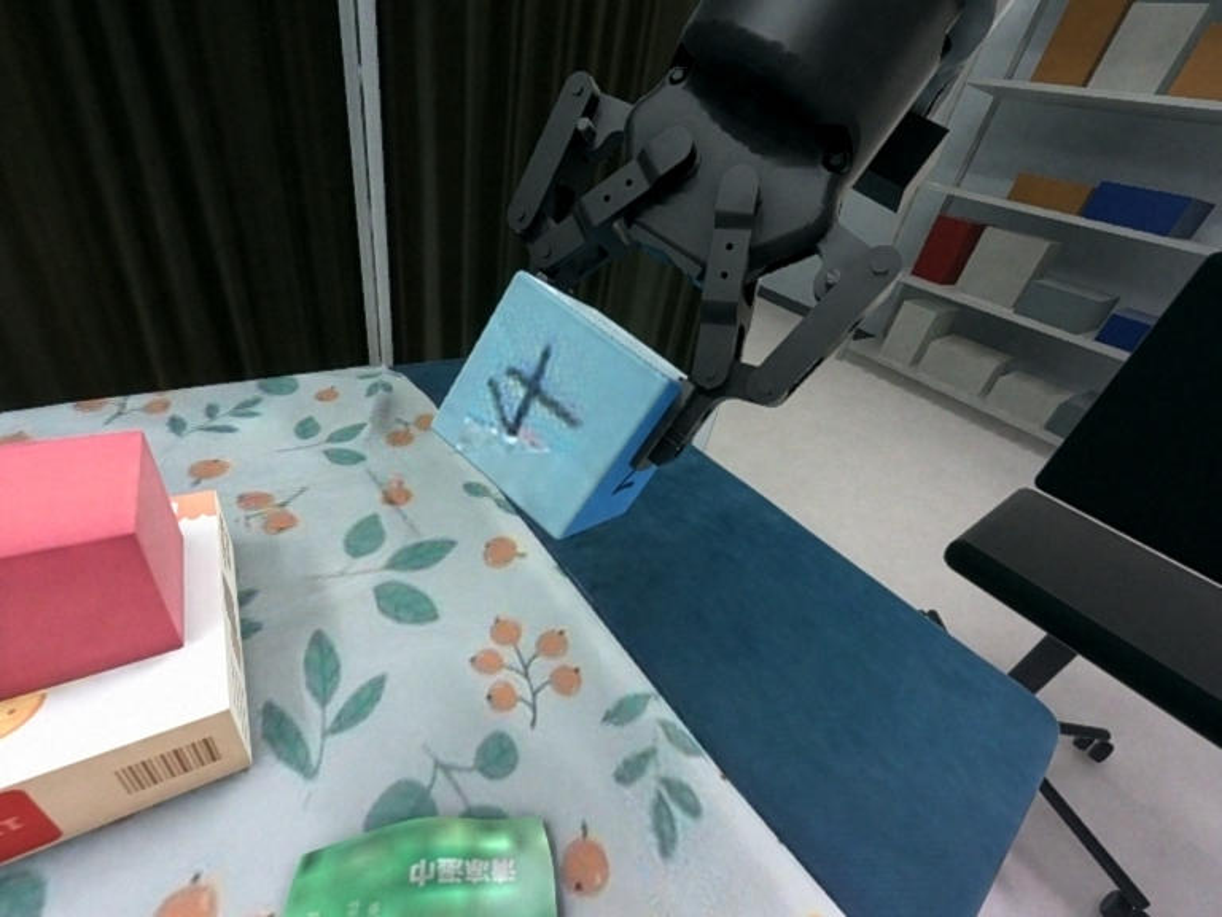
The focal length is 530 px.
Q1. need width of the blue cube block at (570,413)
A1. 0.089 m

